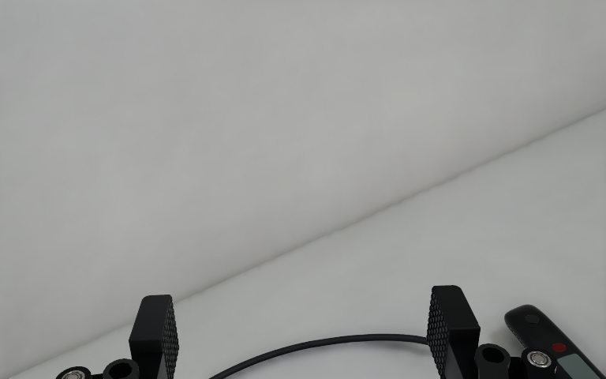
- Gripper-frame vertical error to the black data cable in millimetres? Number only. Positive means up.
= -158
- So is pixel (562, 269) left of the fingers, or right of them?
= right
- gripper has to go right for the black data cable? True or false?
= True
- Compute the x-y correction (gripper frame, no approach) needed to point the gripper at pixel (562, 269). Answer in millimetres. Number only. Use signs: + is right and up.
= 194, -140
